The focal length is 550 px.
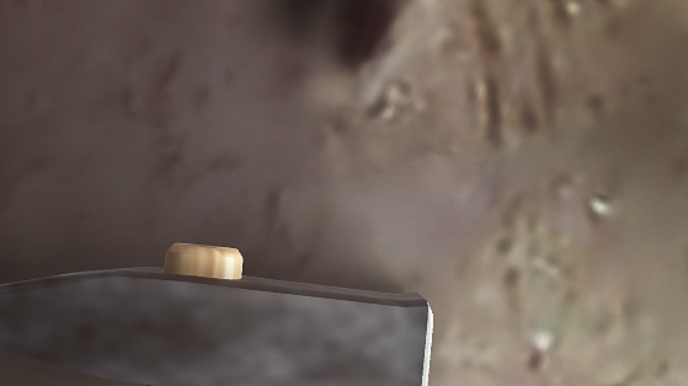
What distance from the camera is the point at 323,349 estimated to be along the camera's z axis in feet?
0.52

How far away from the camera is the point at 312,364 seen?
0.16 meters

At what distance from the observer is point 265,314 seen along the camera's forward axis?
16.0 centimetres

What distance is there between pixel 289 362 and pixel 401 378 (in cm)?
3.3

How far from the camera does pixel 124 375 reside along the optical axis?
15.9 cm

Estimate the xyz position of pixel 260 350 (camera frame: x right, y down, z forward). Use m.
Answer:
(-0.024, 0.046, 0.159)

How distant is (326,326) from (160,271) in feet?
0.19

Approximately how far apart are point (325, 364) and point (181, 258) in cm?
5.5

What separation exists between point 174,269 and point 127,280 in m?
0.01

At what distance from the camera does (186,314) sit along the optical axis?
158mm

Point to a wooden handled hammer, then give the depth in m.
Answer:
(169,321), 0.158 m

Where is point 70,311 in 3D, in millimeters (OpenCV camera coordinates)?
(-80, 35, 159)

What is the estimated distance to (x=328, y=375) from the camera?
15.9 cm

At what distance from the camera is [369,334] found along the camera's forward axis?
160 millimetres

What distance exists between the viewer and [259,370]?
0.521 ft
